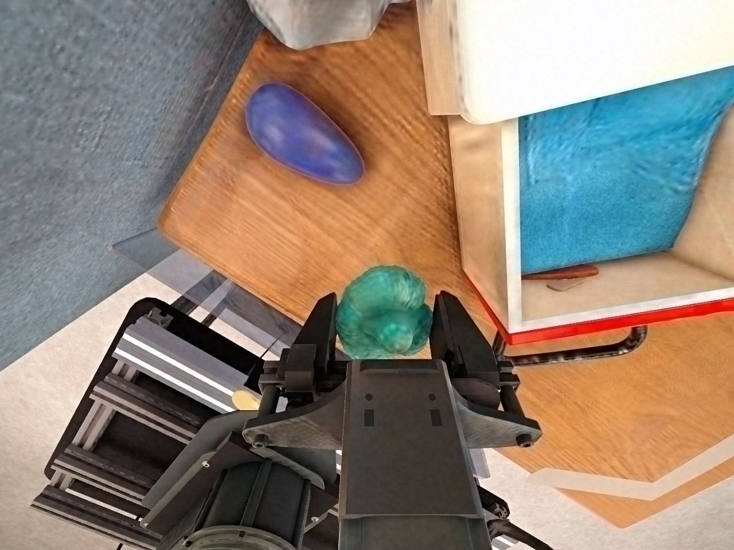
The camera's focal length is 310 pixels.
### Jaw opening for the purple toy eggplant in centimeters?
3.8 cm

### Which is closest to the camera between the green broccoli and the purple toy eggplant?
The green broccoli

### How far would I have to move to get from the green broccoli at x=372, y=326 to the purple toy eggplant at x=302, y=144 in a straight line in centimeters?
10.7 cm

